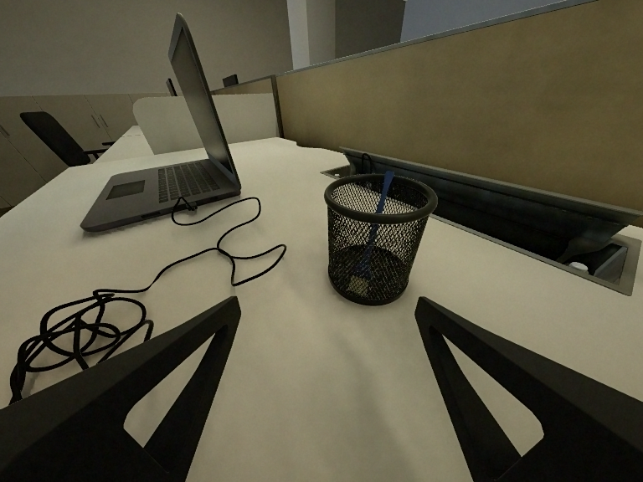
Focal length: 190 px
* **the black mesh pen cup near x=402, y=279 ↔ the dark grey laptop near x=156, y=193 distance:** 481mm
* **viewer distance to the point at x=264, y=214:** 336mm
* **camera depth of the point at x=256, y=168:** 567mm
